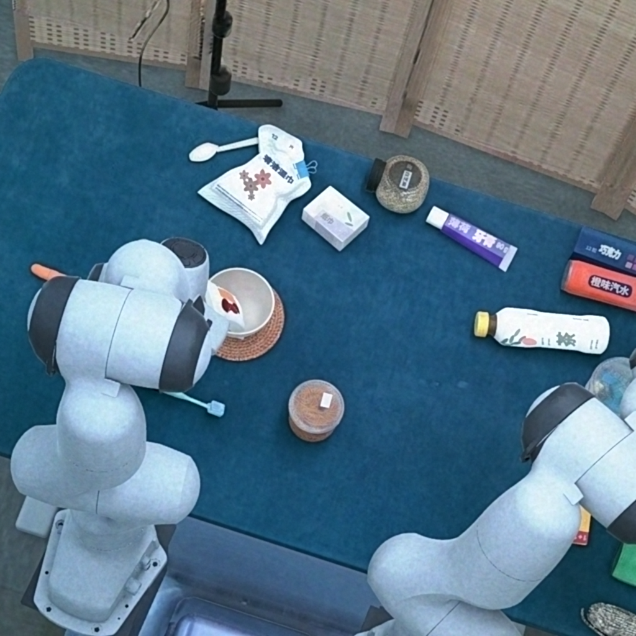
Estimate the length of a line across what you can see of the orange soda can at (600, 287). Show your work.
Physical span ≈ 5.4 cm
Opposite edges: (597, 299), (605, 269)
Span in pixels = √((605 - 597)² + (299 - 269)²) = 31 px
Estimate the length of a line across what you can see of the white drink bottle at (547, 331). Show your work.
Physical span ≈ 5.7 cm
Opposite edges: (546, 347), (549, 313)
Span in pixels = √((549 - 546)² + (347 - 313)²) = 34 px
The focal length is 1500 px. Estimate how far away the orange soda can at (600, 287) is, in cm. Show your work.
Distance from the camera = focal length · physical span / span in pixels = 1500 · 5.4 / 31 = 261.3 cm
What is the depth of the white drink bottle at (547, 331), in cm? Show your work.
Distance from the camera = focal length · physical span / span in pixels = 1500 · 5.7 / 34 = 251.5 cm
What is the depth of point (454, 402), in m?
2.515
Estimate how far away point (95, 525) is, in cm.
211.6
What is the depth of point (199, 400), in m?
2.468
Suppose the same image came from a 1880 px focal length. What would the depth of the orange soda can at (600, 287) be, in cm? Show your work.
Distance from the camera = focal length · physical span / span in pixels = 1880 · 5.4 / 31 = 327.5 cm
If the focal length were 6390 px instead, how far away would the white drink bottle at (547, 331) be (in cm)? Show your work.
Distance from the camera = focal length · physical span / span in pixels = 6390 · 5.7 / 34 = 1071.3 cm
